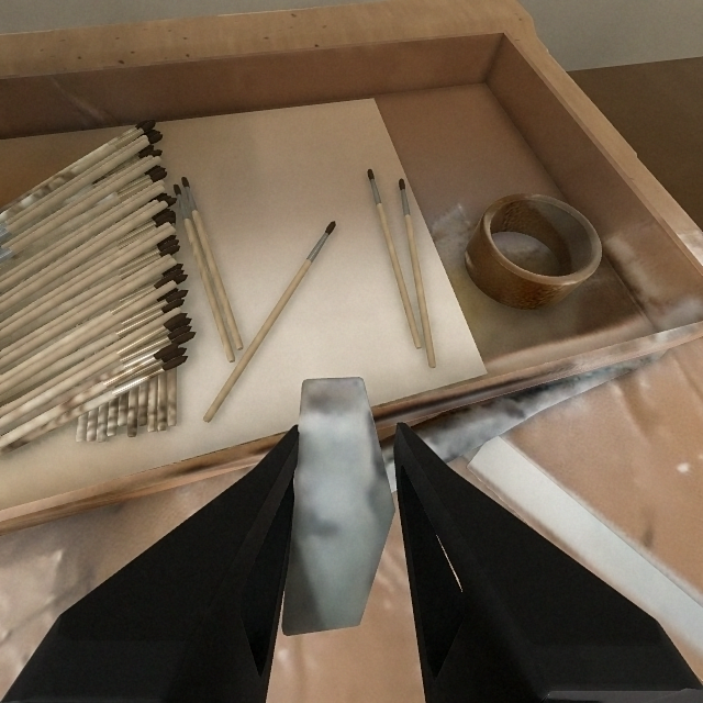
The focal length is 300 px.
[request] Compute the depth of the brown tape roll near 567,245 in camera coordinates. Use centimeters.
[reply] 26.4 cm
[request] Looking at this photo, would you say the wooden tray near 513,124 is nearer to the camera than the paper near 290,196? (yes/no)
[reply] no
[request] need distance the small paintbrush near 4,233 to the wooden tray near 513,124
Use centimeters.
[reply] 52.4 cm
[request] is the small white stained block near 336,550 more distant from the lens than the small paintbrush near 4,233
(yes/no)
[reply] no
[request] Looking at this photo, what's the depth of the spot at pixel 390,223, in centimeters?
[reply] 28.8 cm
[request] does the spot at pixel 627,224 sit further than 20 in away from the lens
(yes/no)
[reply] no
